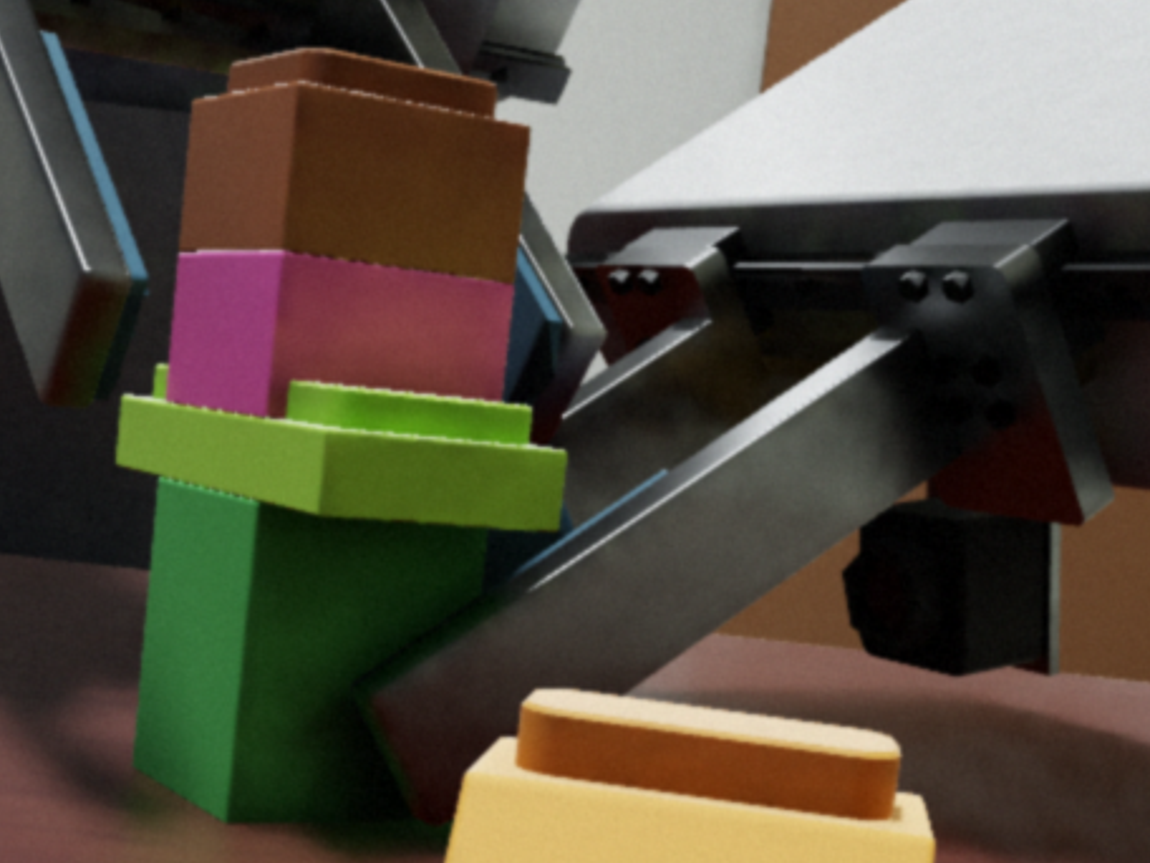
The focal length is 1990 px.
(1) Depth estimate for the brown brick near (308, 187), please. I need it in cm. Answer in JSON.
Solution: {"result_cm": 22.9}
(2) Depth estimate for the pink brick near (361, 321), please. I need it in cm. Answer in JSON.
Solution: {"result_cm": 23.5}
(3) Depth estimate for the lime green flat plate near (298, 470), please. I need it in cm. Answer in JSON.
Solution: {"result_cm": 22.2}
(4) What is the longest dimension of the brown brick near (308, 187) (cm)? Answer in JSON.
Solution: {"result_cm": 4.3}
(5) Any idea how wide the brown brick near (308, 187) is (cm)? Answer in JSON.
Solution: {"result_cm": 2.4}
